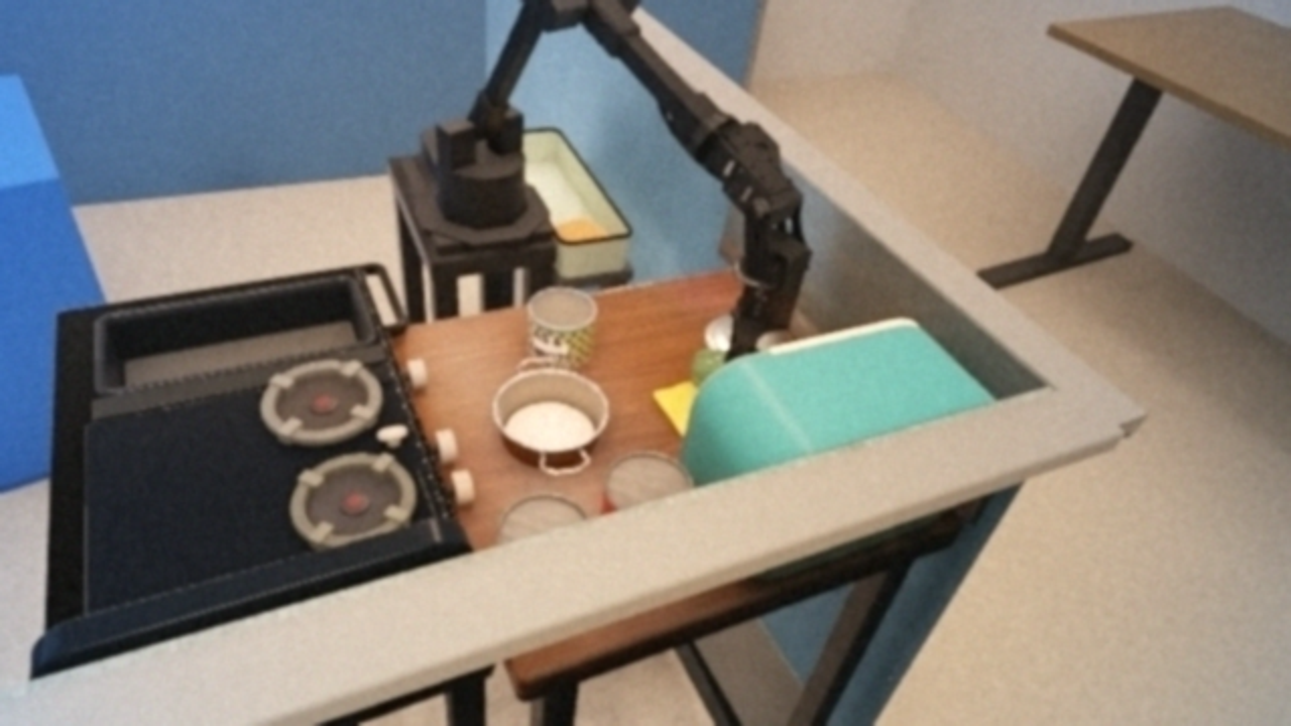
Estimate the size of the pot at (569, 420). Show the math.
Actual span ≈ 10.1 cm
Edges: (496, 393), (599, 439)
Apparent span = √((599 - 496)² + (439 - 393)²) = 113 px
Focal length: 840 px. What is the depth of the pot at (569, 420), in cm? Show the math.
Depth = focal length × actual span / apparent span = 840 × 10.1 / 113 = 75.1 cm
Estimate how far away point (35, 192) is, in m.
1.19
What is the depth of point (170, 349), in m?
0.81
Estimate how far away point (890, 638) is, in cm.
87.9
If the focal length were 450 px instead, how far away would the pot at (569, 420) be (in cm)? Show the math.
Depth = focal length × actual span / apparent span = 450 × 10.1 / 113 = 40.2 cm
